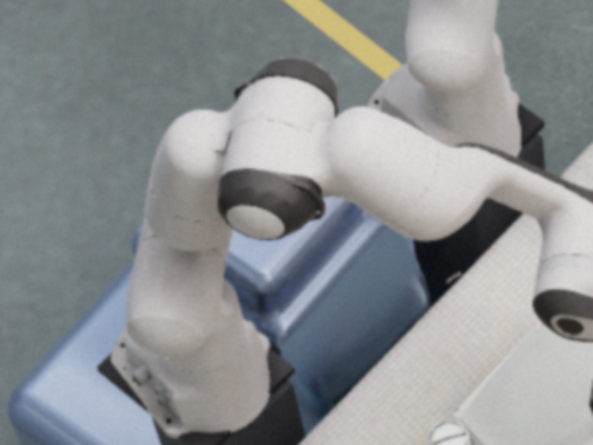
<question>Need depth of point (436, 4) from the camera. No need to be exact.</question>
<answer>Approximately 3.7 m.</answer>
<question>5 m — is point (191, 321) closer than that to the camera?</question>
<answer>Yes</answer>
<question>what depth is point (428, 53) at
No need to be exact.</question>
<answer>3.6 m from the camera.</answer>
